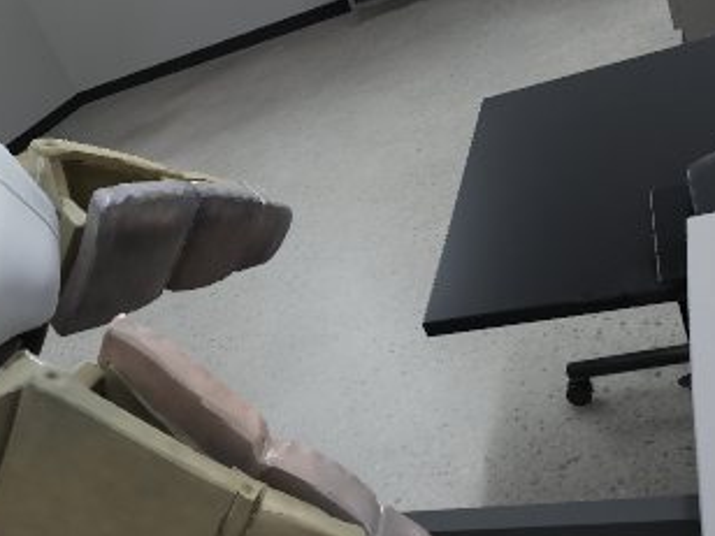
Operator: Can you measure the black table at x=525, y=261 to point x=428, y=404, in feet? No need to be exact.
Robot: Straight line: 3 feet.
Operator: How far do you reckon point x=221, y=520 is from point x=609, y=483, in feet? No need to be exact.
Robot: Just about 5 feet.
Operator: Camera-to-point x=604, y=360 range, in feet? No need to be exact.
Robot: Estimated at 5 feet.
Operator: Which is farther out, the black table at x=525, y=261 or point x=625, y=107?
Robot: Point x=625, y=107.
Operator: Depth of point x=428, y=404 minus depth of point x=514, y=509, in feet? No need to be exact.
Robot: About 5 feet.
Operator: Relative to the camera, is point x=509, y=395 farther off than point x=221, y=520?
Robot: Yes
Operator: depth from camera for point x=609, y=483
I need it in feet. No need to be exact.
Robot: Point x=609, y=483 sits about 5 feet away.
